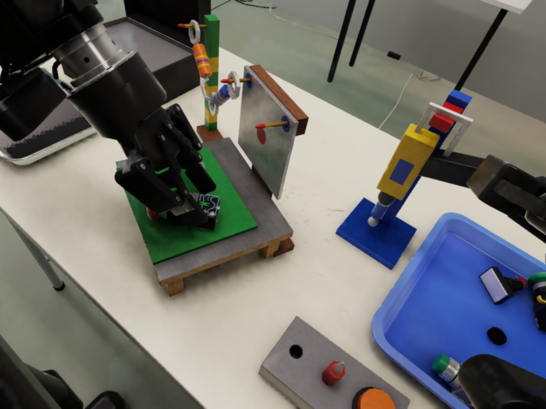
Depth to the orange resistor near <200, 56>, please.
1) 94.4 cm 2) 48.5 cm
Answer:
2
So how much further back is the surface at <77, 154> than the silver plate near <268, 154>, then?
1) 21.8 cm 2) 13.4 cm
Answer:
2
Estimate depth: the black switch near <500, 287>.
1) 47.2 cm 2) 23.5 cm 3) 95.1 cm
Answer:
1
Please report the distance between the lens and the surface at <314, 359>.
1) 37.2 cm 2) 23.1 cm 3) 14.3 cm
Answer:
1
How far does the surface at <107, 351> lie from the point of view of this shot?
1) 103.8 cm 2) 417.9 cm 3) 51.7 cm 4) 208.3 cm
Answer:
1
